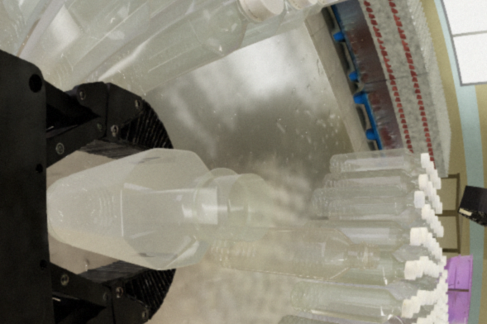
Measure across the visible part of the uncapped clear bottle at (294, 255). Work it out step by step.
True span ≈ 5.4 cm
Endpoints: (294, 275), (295, 227)
Span in the image = √((295 - 294)² + (275 - 227)²) = 48 px
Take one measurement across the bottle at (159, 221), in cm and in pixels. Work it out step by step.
True span ≈ 5.3 cm
Endpoints: (159, 148), (159, 270)
Span in the image = 270 - 148 = 122 px
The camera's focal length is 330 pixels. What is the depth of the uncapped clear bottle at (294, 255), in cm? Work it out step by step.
Distance from the camera = focal length × true span / span in the image = 330 × 5.4 / 48 = 37.1 cm
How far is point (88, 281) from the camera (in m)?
0.107
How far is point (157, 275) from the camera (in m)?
0.164
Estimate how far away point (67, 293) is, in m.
0.094
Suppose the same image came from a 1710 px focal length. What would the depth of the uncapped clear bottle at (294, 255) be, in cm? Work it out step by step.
Distance from the camera = focal length × true span / span in the image = 1710 × 5.4 / 48 = 192.4 cm
